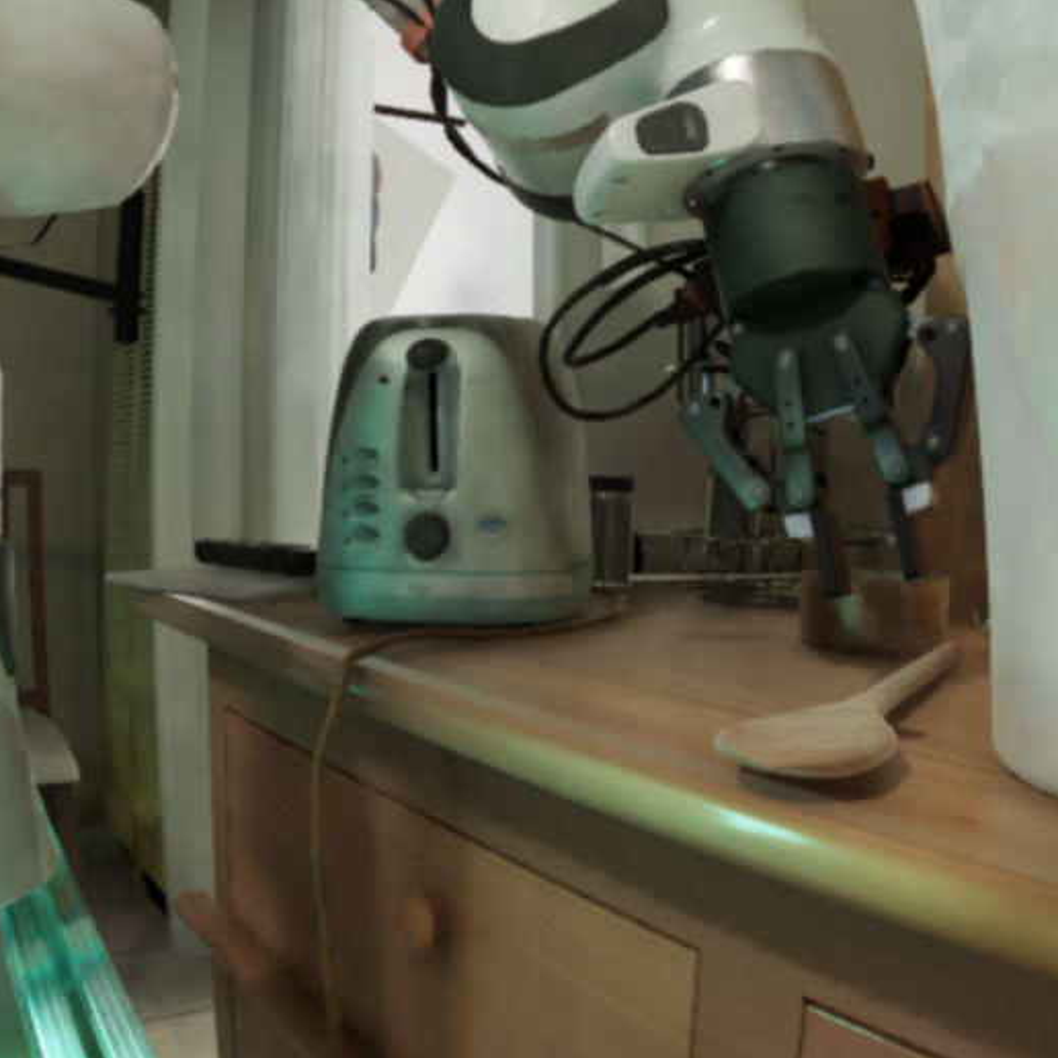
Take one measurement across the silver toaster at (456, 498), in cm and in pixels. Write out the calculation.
True span ≈ 17.8 cm
Edges: (453, 622), (461, 313)
Span in the image = √((461 - 453)² + (622 - 313)²) = 309 px
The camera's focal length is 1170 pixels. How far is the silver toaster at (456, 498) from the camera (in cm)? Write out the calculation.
Depth = focal length × true span / span in the image = 1170 × 17.8 / 309 = 67.4 cm
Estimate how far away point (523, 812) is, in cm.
53.9
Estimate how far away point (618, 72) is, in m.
0.484
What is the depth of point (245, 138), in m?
2.108
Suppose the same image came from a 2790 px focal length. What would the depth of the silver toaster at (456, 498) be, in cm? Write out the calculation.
Depth = focal length × true span / span in the image = 2790 × 17.8 / 309 = 160.7 cm
